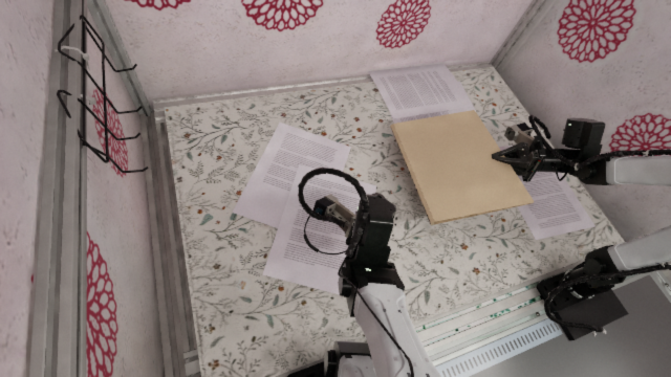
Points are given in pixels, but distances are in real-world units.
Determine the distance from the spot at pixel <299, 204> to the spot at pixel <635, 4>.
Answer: 38.7 inches
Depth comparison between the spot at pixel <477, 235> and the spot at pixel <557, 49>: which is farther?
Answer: The spot at pixel <557, 49>
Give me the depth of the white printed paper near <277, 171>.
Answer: 33.5 inches
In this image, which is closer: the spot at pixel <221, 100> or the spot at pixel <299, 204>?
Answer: The spot at pixel <299, 204>
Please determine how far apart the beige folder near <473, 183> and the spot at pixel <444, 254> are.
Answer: 7.3 inches
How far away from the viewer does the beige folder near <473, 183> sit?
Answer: 30.7 inches
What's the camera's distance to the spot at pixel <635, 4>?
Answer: 33.3 inches
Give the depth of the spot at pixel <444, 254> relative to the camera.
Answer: 32.1 inches
